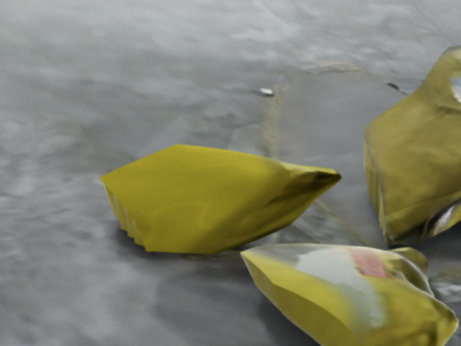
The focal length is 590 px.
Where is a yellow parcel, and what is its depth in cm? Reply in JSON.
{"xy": [227, 211], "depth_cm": 77.2}
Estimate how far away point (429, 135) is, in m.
0.866
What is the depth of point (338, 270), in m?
0.665
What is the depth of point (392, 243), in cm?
82.7
